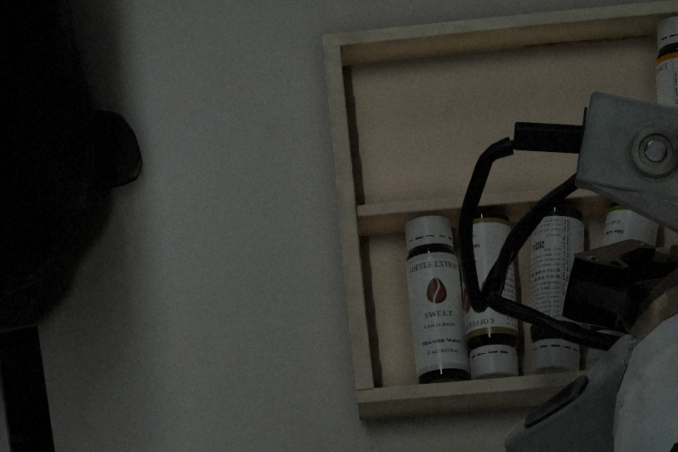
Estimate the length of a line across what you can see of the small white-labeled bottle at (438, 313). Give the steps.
Real size ~ 2.4 cm
Opposite edges: (411, 316), (463, 311)
Apparent size = sqrt((463 - 411)**2 + (316 - 311)**2) = 52 px
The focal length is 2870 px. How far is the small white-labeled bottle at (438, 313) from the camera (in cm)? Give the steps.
Depth = focal length * real size / apparent size = 2870 * 2.4 / 52 = 132.5 cm
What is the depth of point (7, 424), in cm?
129.7
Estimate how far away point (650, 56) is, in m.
1.353
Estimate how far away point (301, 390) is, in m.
1.299
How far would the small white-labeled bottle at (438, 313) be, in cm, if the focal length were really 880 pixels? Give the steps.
Depth = focal length * real size / apparent size = 880 * 2.4 / 52 = 40.6 cm
